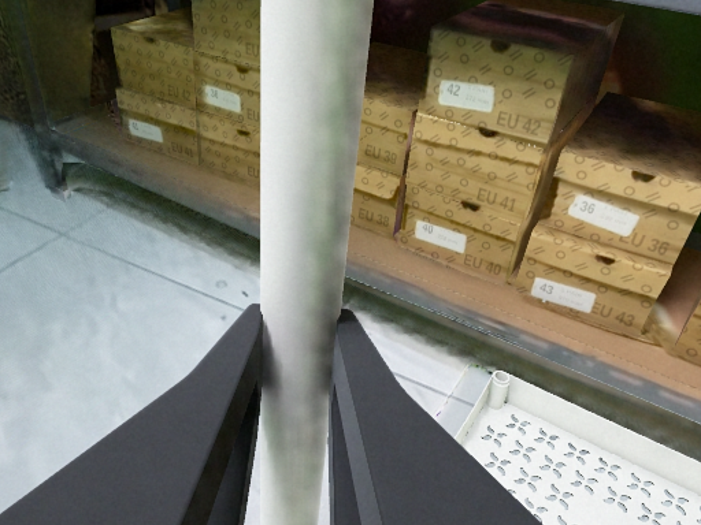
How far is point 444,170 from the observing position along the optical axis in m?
0.769

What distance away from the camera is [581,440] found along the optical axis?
742 mm

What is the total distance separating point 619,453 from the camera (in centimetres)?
72.5

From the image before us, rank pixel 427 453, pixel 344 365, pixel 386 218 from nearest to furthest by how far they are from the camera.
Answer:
pixel 427 453 < pixel 344 365 < pixel 386 218

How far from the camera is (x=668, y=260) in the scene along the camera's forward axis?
695 millimetres

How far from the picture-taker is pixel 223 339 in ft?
0.311

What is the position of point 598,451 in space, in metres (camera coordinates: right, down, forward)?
(0.291, 0.224, 0.732)

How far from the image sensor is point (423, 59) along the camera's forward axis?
953 millimetres

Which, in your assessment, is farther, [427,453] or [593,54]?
[593,54]

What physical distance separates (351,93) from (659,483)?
762mm

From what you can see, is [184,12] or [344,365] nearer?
[344,365]

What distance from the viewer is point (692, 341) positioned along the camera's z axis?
70.7cm

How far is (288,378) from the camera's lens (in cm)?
11.2

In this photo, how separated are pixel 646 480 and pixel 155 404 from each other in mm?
762

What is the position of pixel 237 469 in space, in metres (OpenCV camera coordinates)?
(-0.019, 0.035, 0.100)

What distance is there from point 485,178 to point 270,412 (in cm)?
66.2

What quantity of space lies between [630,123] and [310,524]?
30.14 inches
